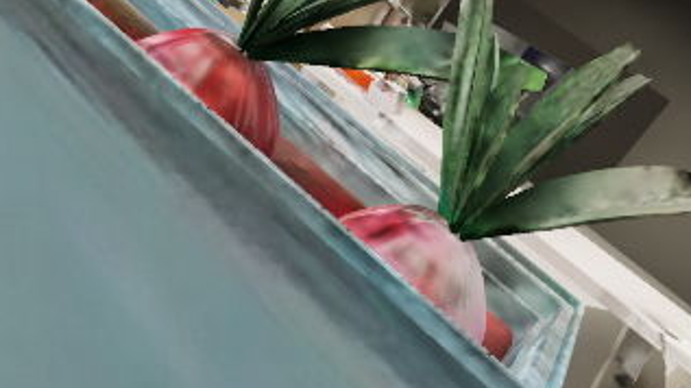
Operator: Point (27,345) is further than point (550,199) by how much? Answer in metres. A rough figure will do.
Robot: Close to 0.03 m.
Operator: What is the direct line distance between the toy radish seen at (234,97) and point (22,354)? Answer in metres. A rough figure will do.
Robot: Roughly 0.09 m.
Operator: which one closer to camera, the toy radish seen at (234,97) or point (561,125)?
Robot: The closer one is point (561,125).
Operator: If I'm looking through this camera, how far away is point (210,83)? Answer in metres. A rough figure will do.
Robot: 0.17 m or so.
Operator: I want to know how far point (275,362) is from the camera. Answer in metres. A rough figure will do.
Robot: 0.14 m from the camera.
